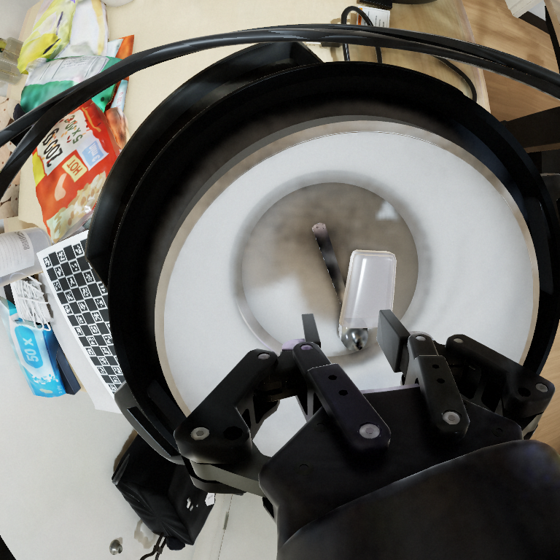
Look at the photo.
From the tips of the fingers, how far forward along the approach axis is the spoon @ (x=324, y=236)?
(A) 116 mm (B) 53 mm
(A)
Which vertical way does the arm shift, in its camera's picture, to aim straight at the spoon @ (x=324, y=236)?
(A) up (B) down
(A)
I need to know whether pixel (x=413, y=313) is less than 90 mm from the hand's fingertips.
(A) No (B) Yes
(A)
Should the TCP slide left or right to align with the translucent white container @ (x=374, y=296)?
(A) right (B) left
(A)
